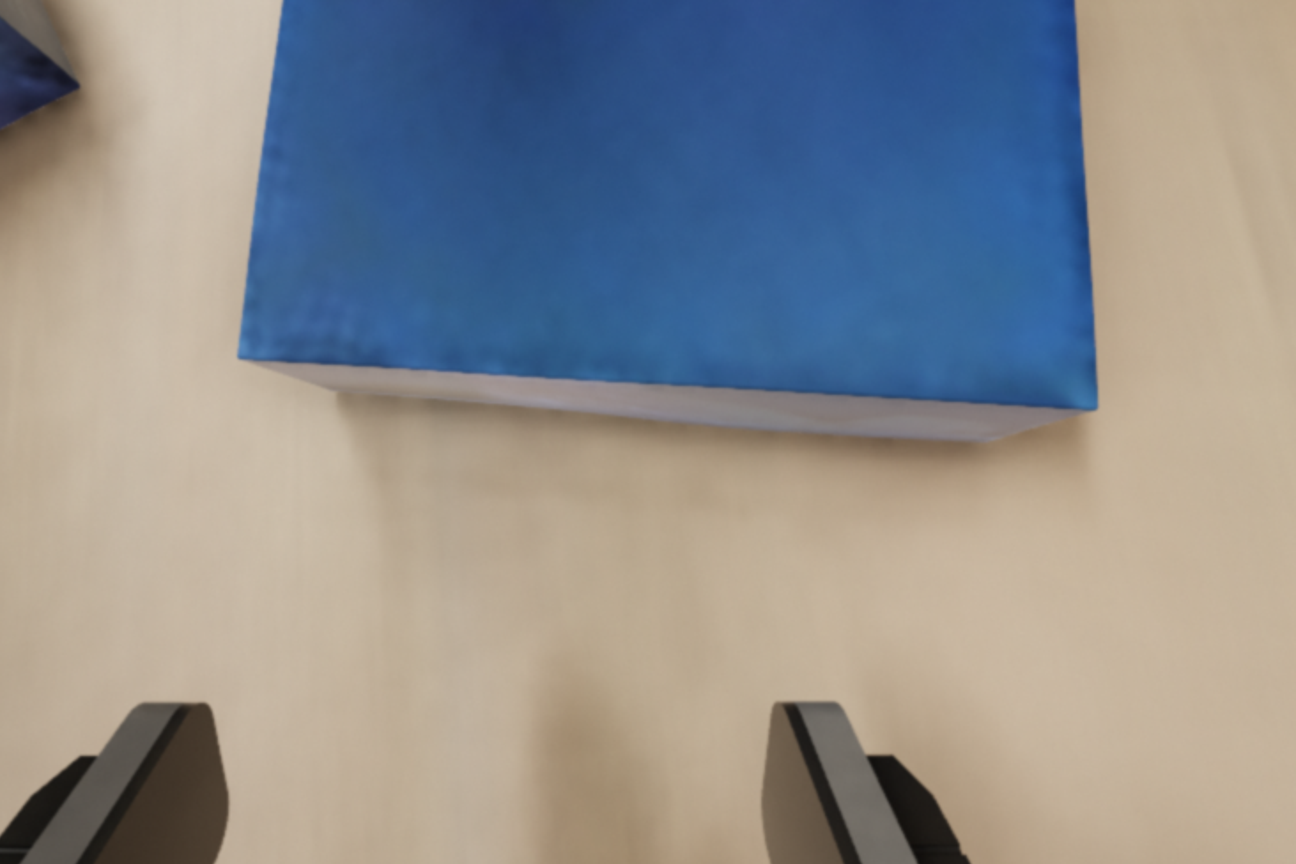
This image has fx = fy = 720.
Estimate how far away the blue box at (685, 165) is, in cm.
13.5
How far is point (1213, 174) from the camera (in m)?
0.16
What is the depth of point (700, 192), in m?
0.14
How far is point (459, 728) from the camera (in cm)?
16.3
